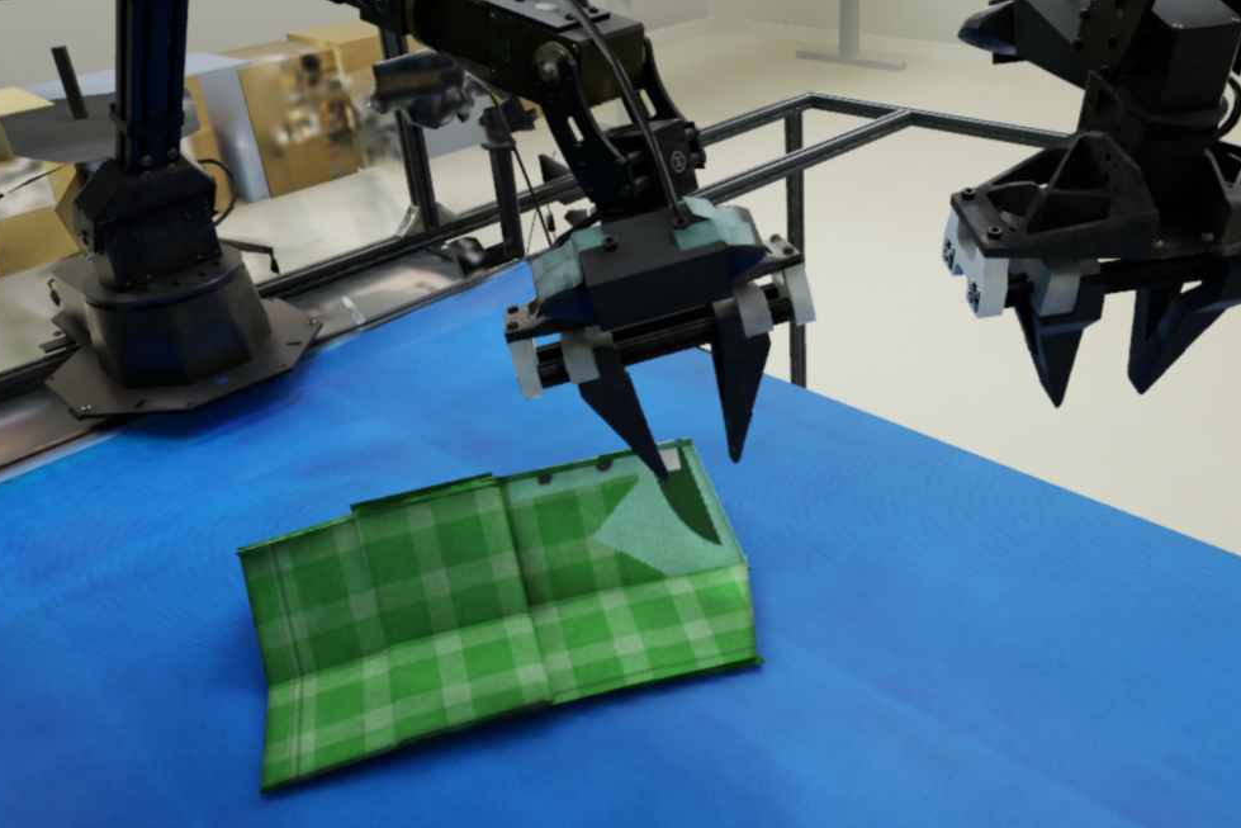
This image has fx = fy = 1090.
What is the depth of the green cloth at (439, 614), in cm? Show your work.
Actual size ≈ 27.7 cm
Edges: (262, 661), (735, 537)
Size in pixels = sqrt((735 - 262)^2 + (661 - 537)^2) = 489 px
Depth = focal length * actual size / size in pixels = 1090 * 27.7 / 489 = 61.7 cm
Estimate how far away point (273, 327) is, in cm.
95.1
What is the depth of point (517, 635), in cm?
61.0
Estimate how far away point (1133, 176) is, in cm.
41.8
